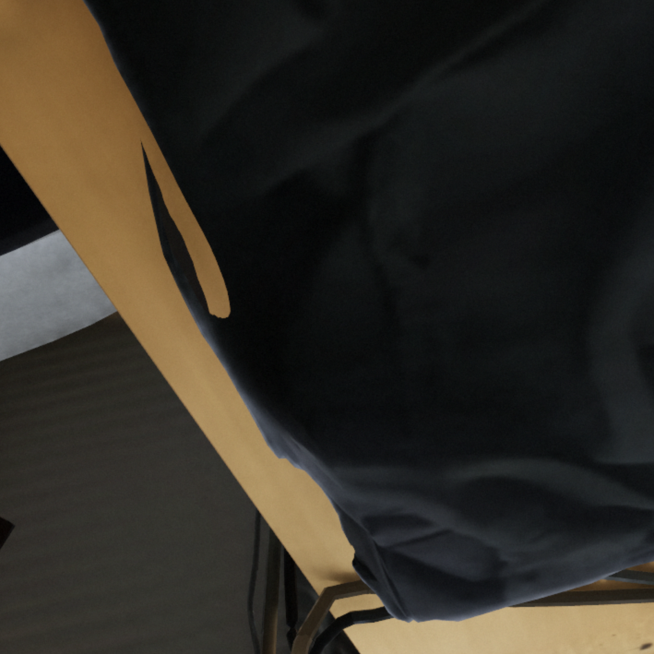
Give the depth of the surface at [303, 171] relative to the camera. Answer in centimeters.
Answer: Approx. 19.4 cm
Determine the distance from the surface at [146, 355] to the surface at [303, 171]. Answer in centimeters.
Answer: Approx. 98.3 cm
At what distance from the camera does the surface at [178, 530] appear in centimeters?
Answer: Approx. 97.7 cm
